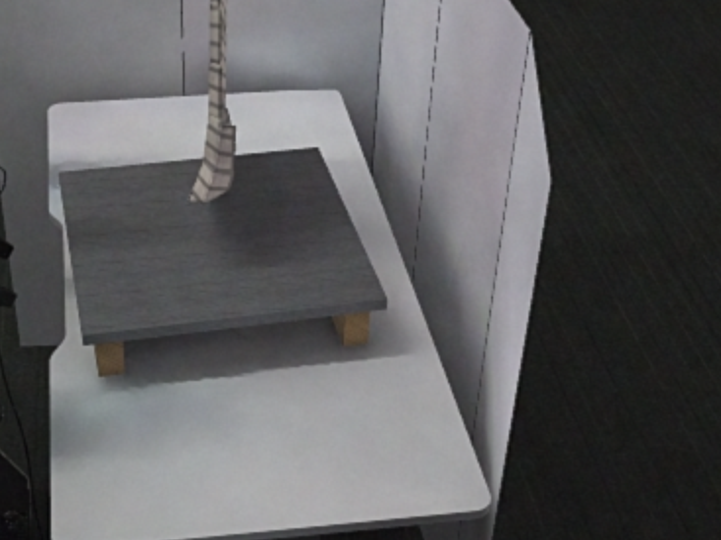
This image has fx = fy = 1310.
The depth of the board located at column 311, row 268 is 7 feet.
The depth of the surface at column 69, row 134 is 8 feet.
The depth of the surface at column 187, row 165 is 7 feet.
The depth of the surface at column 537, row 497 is 9 feet.
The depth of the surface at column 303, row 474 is 6 feet.
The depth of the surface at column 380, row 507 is 6 feet.
